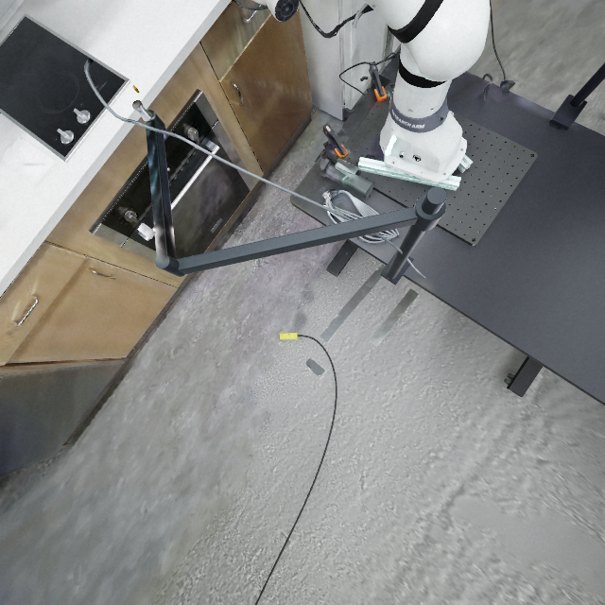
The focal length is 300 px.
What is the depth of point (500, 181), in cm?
80.3
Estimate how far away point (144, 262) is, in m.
1.282
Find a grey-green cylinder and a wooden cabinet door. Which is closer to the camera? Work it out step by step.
Grey-green cylinder: at (359, 186), depth ~ 83.3 cm
Wooden cabinet door: at (271, 69), depth ~ 122.4 cm
Compare the depths: 83.3 < 122.4
Closer: grey-green cylinder
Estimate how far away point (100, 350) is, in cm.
138.2
